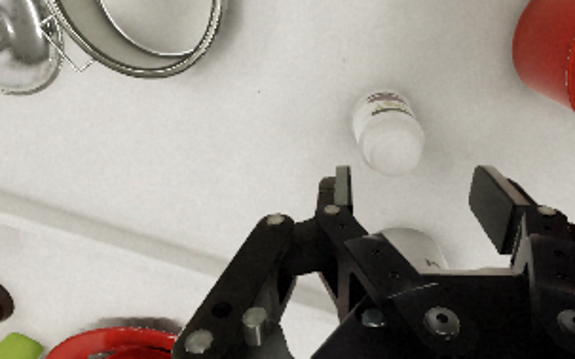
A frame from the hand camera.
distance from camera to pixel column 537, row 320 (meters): 0.070
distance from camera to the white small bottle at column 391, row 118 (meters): 0.208
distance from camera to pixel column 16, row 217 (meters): 0.312
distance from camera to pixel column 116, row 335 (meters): 0.374
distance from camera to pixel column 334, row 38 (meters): 0.242
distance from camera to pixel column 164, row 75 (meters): 0.228
